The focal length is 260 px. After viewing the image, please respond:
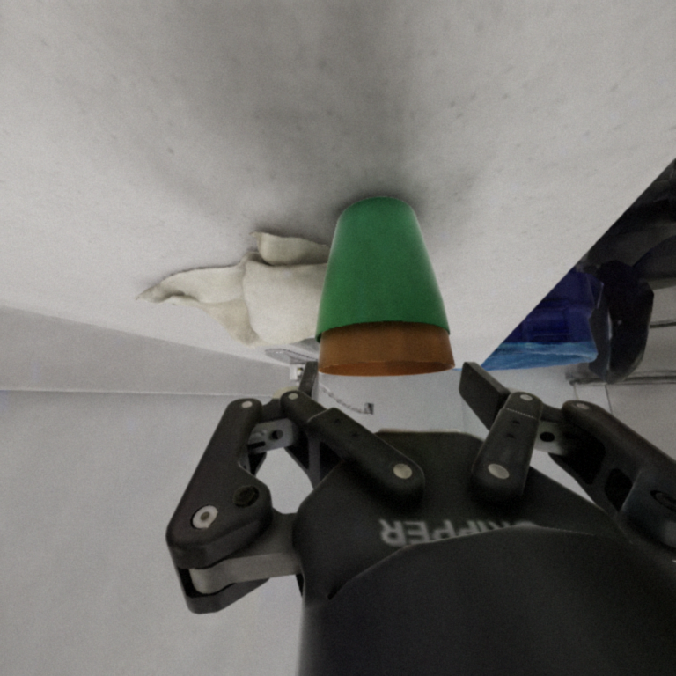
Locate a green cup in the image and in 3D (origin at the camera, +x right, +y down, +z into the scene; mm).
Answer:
(388,259), at (25, -39, 131)

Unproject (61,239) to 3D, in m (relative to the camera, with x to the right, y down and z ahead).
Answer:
(-0.203, -0.072, 0.194)

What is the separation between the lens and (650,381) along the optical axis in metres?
1.173

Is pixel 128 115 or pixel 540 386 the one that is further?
pixel 540 386

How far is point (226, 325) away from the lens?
1.022 ft

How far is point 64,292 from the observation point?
29.0 centimetres

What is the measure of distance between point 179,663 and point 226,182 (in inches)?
32.83

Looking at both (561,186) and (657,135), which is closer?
(657,135)

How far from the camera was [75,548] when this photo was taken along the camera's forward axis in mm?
385

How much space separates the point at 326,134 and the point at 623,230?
6.511ft

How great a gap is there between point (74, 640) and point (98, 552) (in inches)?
4.09

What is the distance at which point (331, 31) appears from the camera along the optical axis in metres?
0.085

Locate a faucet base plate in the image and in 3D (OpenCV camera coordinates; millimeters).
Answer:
(289, 356), at (-116, 43, 626)

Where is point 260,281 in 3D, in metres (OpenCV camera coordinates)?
(-0.061, -0.045, 0.207)

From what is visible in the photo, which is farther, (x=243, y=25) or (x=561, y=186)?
(x=561, y=186)

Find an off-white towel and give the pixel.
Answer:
(279, 306)

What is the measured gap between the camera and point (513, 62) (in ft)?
0.302

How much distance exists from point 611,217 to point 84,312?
0.552m

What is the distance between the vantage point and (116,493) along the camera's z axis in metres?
0.438

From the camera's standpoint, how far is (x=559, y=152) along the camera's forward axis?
0.126 meters
